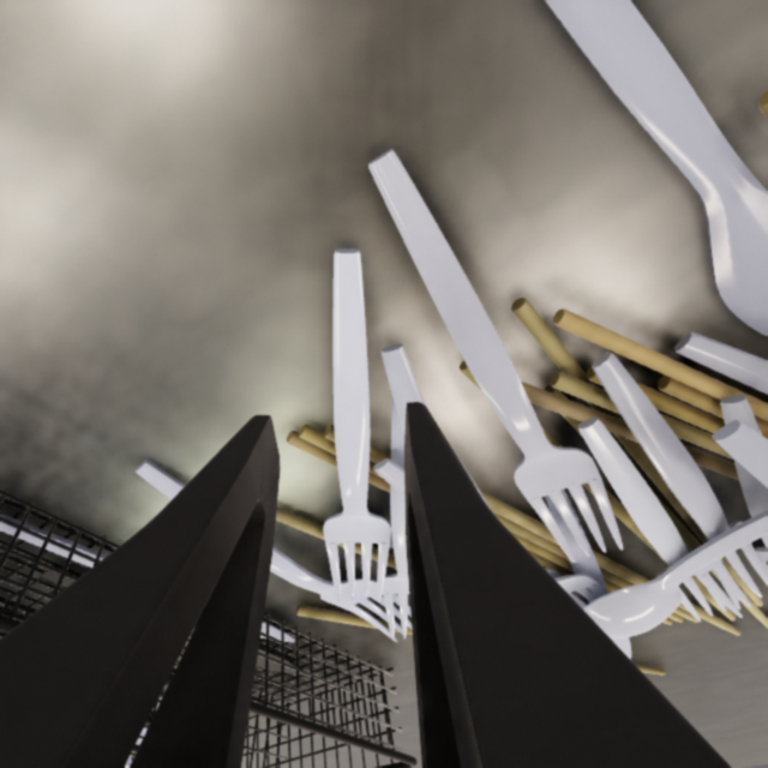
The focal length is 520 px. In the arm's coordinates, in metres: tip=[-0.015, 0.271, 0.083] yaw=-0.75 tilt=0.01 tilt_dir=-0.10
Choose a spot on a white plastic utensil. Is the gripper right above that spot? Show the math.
White plastic utensil: at (420, 231)
Spot straight below the gripper: (350, 302)
Offset right in the picture ≈ 0.017 m
Offset up in the picture ≈ 0.020 m
Picture right, in the arm's axes = (cos(yaw), sin(yaw)) = (cos(-0.75), sin(-0.75)) = (0.732, -0.682)
Picture up, in the arm's axes = (-sin(yaw), cos(yaw)) = (0.682, 0.732)
Move = offset right * picture right + offset up * picture up = 0.017 * (0.732, -0.682) + 0.020 * (0.682, 0.732) = (0.026, 0.003) m
New position = tip + move = (-0.015, 0.271) + (0.026, 0.003) = (0.011, 0.274) m
Distance to move = sqrt(0.026^2 + 0.003^2) = 0.026 m
Lined up (within 0.02 m)? 0.026 >= 0.02, so no
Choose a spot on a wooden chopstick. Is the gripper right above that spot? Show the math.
Wooden chopstick: at (294, 439)
Spot straight below the gripper: (350, 302)
Offset right in the picture ≈ -0.019 m
Offset up in the picture ≈ -0.052 m
Picture right, in the arm's axes = (cos(yaw), sin(yaw)) = (cos(-0.75), sin(-0.75)) = (0.732, -0.682)
Picture up, in the arm's axes = (-sin(yaw), cos(yaw)) = (0.682, 0.732)
Move = offset right * picture right + offset up * picture up = -0.019 * (0.732, -0.682) + (-0.052) * (0.682, 0.732) = (-0.049, -0.025) m
New position = tip + move = (-0.015, 0.271) + (-0.049, -0.025) = (-0.064, 0.246) m
Distance to move = sqrt((-0.049)^2 + (-0.025)^2) = 0.055 m
Lined up (within 0.02 m)? 0.055 >= 0.02, so no
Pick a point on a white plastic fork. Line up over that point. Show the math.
White plastic fork: at (349, 419)
Spot straight below the gripper: (350, 302)
Offset right in the picture ≈ -0.001 m
Offset up in the picture ≈ -0.036 m
Picture right, in the arm's axes = (cos(yaw), sin(yaw)) = (cos(-0.75), sin(-0.75)) = (0.732, -0.682)
Picture up, in the arm's axes = (-sin(yaw), cos(yaw)) = (0.682, 0.732)
Move = offset right * picture right + offset up * picture up = -0.001 * (0.732, -0.682) + (-0.036) * (0.682, 0.732) = (-0.025, -0.026) m
New position = tip + move = (-0.015, 0.271) + (-0.025, -0.026) = (-0.040, 0.245) m
Distance to move = sqrt((-0.025)^2 + (-0.026)^2) = 0.036 m
Lined up before moving (within 0.02 m)? 0.036 >= 0.02, so no
